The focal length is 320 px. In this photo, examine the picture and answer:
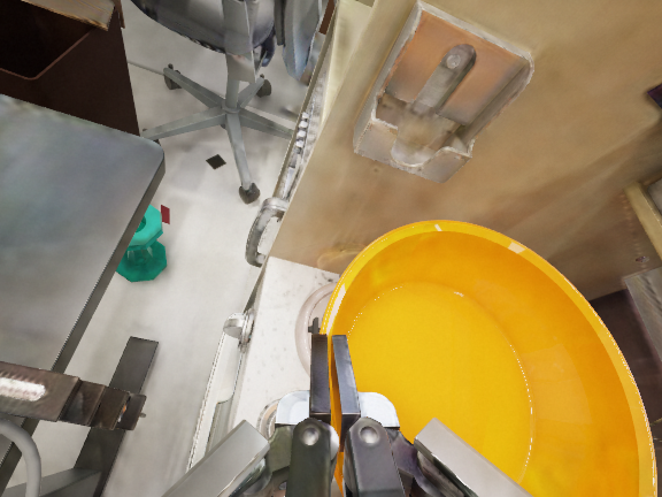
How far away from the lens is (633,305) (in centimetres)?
37.1

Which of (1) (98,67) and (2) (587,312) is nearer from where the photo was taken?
(2) (587,312)

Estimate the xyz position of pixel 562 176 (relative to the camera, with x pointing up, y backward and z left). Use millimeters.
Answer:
(54, -250, -171)

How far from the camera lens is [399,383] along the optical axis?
172 millimetres

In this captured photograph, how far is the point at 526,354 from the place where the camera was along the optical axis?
0.197m

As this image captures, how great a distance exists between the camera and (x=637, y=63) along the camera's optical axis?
7.13 inches

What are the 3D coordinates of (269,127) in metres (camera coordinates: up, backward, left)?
(0.445, -1.150, 0.232)

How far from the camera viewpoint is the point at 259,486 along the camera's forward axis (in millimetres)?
83

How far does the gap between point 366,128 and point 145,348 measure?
2.498 feet

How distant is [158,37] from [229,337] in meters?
1.505

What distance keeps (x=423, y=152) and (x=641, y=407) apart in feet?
0.578

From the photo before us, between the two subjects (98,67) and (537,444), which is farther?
(98,67)

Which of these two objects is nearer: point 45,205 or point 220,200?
point 45,205

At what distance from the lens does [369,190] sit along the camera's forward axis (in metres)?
0.274

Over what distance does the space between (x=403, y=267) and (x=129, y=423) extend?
0.207 meters

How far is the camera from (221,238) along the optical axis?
3.242 feet

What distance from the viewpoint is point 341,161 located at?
249mm
